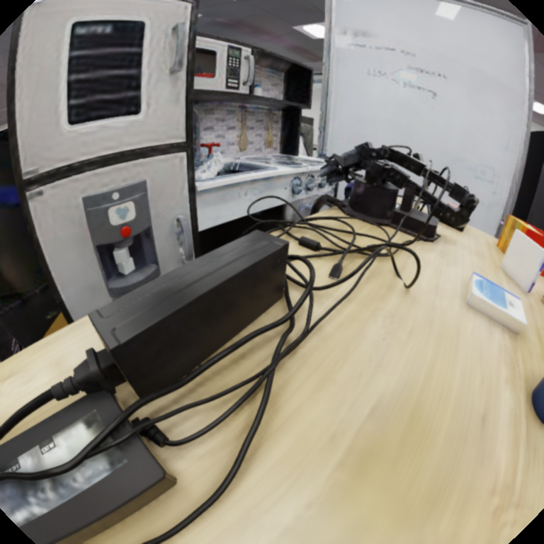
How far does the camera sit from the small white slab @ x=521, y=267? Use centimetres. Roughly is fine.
30 cm
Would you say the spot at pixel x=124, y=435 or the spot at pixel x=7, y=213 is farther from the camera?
the spot at pixel x=7, y=213
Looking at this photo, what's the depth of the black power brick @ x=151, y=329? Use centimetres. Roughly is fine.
12 cm
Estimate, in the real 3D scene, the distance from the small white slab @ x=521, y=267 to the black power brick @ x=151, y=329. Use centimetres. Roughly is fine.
58 cm
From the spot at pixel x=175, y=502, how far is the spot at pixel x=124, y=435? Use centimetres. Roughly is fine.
5 cm
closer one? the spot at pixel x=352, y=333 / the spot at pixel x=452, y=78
the spot at pixel x=352, y=333
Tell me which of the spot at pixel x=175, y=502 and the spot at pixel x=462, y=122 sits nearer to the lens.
the spot at pixel x=175, y=502
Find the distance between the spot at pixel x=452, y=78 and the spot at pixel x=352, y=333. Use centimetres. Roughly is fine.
128 cm
